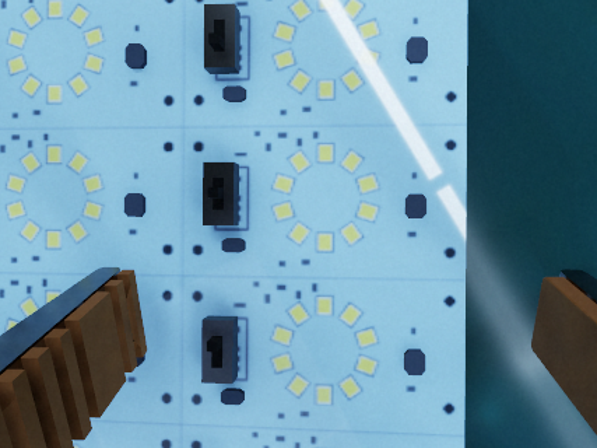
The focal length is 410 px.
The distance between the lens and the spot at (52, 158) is 3.7 inches.
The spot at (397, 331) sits 3.3 inches from the camera.
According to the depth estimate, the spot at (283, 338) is 3.5 inches from the camera.
